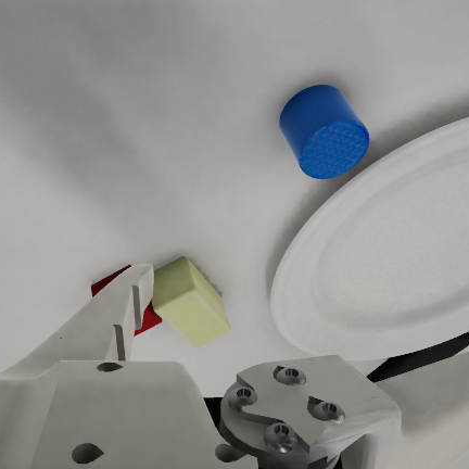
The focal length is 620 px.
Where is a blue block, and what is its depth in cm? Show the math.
Pixel: (327, 155)
Edges: (297, 93), (348, 170)
Span in pixels = sqrt((348 - 297)^2 + (170 - 93)^2) = 92 px
Actual span ≈ 3.3 cm
Depth = focal length * actual span / span in pixels = 620 * 3.3 / 92 = 22.2 cm
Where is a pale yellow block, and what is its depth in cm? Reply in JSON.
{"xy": [189, 314], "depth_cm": 26.3}
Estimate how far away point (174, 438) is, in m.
0.09
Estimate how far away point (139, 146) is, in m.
0.22
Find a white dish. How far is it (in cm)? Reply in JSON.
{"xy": [396, 268], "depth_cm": 31.4}
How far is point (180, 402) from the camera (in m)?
0.10
